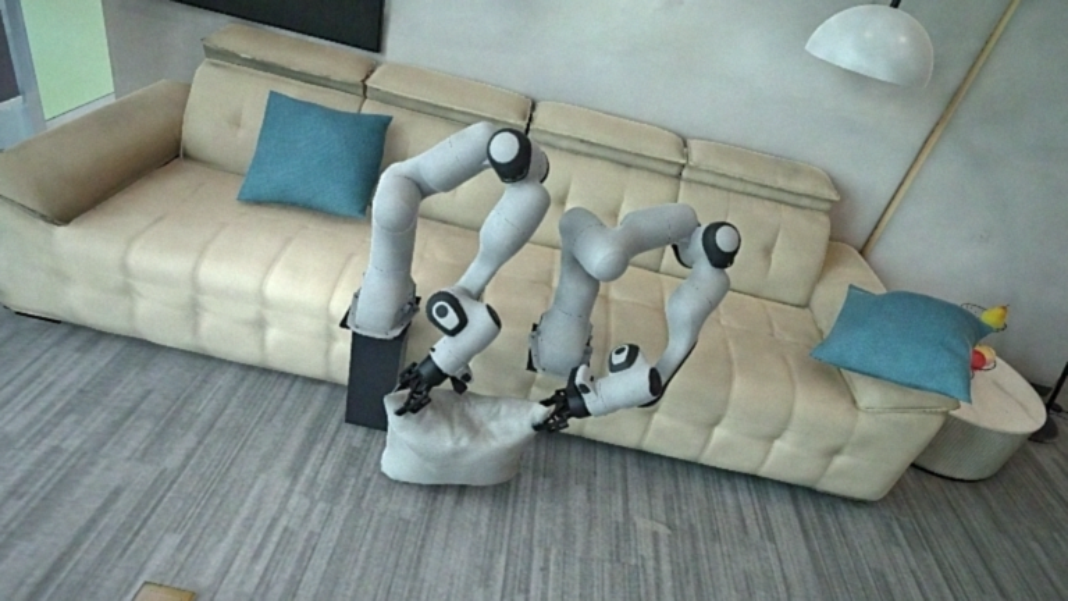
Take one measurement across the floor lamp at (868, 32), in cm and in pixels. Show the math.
Real size ≈ 31.6 cm
Edges: (828, 19), (932, 54)
Size in pixels = sqrt((932 - 828)^2 + (54 - 19)^2) = 110 px
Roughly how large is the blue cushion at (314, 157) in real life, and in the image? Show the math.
Real size ≈ 42.4 cm
Edges: (255, 145), (379, 171)
Size in pixels = sqrt((379 - 255)^2 + (171 - 145)^2) = 127 px
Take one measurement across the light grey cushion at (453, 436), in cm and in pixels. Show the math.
Real size ≈ 37.7 cm
Edges: (388, 434), (532, 440)
Size in pixels = sqrt((532 - 388)^2 + (440 - 434)^2) = 144 px
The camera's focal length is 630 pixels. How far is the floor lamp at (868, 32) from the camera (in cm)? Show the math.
Distance from the camera = focal length * real size / size in pixels = 630 * 31.6 / 110 = 181.0 cm
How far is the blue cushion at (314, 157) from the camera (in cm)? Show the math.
Distance from the camera = focal length * real size / size in pixels = 630 * 42.4 / 127 = 210.3 cm
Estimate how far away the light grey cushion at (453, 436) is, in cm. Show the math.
Distance from the camera = focal length * real size / size in pixels = 630 * 37.7 / 144 = 164.9 cm
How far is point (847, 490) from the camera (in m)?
2.06
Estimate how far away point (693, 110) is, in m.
2.44
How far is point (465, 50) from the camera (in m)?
2.39
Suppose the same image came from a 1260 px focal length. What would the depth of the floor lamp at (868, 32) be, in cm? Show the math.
Distance from the camera = focal length * real size / size in pixels = 1260 * 31.6 / 110 = 362.0 cm
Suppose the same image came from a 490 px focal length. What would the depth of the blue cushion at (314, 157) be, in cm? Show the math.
Distance from the camera = focal length * real size / size in pixels = 490 * 42.4 / 127 = 163.6 cm
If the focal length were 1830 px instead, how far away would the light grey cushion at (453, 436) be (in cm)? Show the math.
Distance from the camera = focal length * real size / size in pixels = 1830 * 37.7 / 144 = 479.1 cm
